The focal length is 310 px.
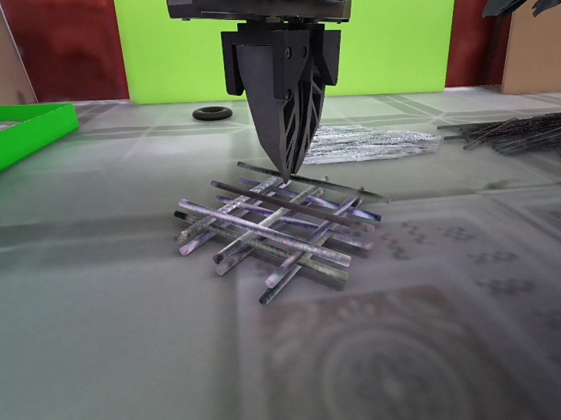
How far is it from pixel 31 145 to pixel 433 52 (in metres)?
0.673

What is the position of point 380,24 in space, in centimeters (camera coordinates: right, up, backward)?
(18.8, 35.0, -57.9)

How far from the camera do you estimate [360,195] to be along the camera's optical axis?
19.1 centimetres

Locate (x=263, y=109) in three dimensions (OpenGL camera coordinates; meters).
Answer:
(-0.009, 0.056, -0.172)

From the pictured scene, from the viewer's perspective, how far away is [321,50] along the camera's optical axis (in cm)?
17.6

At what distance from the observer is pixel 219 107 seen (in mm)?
474

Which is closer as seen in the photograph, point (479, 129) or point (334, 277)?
point (334, 277)

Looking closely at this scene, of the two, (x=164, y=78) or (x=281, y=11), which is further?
(x=164, y=78)

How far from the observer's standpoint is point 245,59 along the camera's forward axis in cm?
16.2

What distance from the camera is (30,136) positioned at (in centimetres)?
32.8

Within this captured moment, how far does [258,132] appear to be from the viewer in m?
0.184

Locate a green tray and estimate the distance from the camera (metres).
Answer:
(34,125), 0.334 metres

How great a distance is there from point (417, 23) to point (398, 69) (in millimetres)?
86

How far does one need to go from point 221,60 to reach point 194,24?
0.071m

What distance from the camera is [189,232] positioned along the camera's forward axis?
6.75 inches

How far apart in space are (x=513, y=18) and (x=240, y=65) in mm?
690

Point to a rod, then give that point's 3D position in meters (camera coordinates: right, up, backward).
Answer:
[385, 199], at (0.063, 0.006, -0.183)

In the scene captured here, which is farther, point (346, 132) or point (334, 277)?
point (346, 132)

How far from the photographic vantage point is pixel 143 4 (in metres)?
0.525
